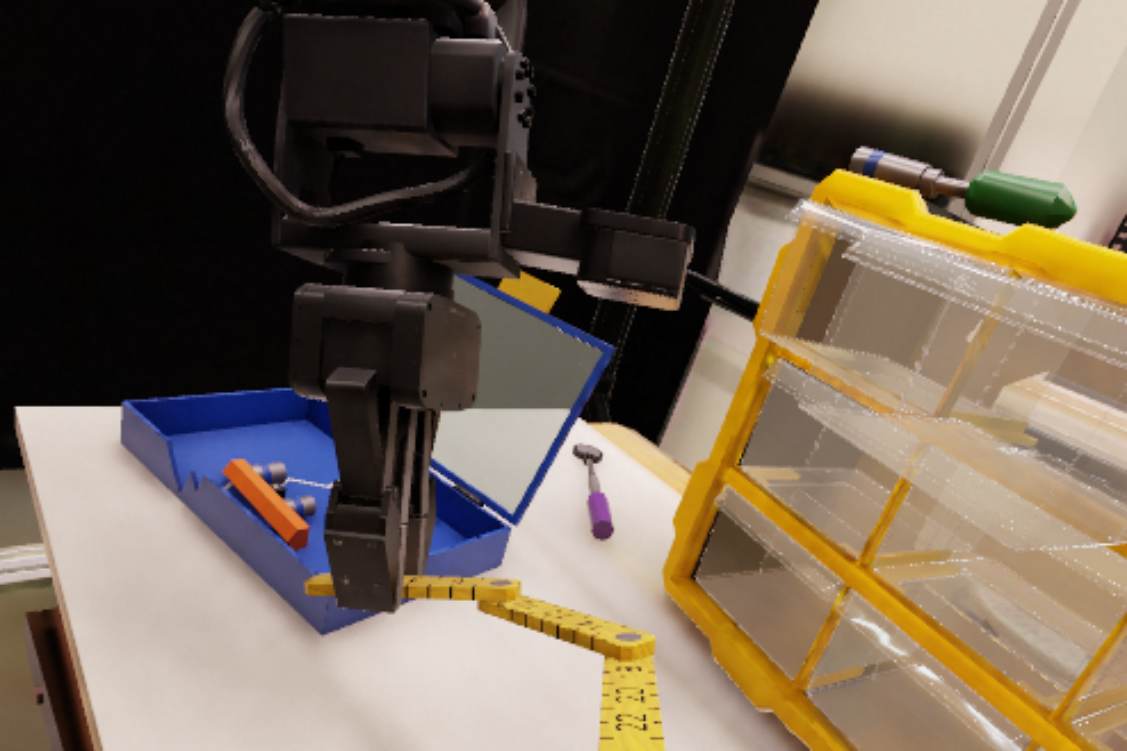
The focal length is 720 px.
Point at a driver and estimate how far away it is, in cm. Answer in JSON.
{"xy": [1014, 206], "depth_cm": 39.2}
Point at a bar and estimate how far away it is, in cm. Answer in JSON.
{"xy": [270, 503], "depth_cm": 47.3}
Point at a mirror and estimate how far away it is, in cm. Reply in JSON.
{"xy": [596, 505], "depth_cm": 61.8}
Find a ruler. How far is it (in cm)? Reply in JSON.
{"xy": [630, 699], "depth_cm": 22.6}
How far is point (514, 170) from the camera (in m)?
0.291
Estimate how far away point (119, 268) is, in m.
1.345
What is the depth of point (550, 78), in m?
1.797
